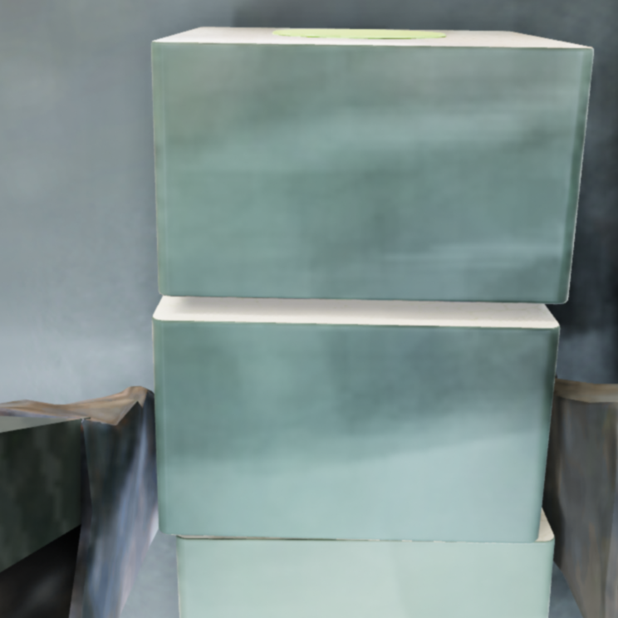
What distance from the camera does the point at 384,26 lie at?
117 millimetres

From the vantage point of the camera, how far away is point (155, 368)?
3.38 inches

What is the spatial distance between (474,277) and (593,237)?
0.049m

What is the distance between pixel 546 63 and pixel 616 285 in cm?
5.8

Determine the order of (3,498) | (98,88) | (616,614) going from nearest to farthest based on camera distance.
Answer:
(3,498) < (616,614) < (98,88)

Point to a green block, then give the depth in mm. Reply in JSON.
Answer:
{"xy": [368, 118], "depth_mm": 79}

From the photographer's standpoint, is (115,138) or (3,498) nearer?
(3,498)

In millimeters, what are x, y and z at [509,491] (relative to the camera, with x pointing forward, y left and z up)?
(89, -18, -17)

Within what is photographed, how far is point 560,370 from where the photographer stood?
132 millimetres

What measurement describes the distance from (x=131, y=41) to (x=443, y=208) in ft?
0.181

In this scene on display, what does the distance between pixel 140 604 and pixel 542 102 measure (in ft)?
0.325

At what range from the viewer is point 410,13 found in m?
0.117

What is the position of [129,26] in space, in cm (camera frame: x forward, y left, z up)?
(11.7, 2.2, 3.5)

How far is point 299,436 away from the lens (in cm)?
8.7

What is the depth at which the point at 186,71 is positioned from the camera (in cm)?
7.8

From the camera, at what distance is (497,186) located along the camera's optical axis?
3.16 inches

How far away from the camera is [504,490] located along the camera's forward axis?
3.50 inches

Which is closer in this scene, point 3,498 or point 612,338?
point 3,498
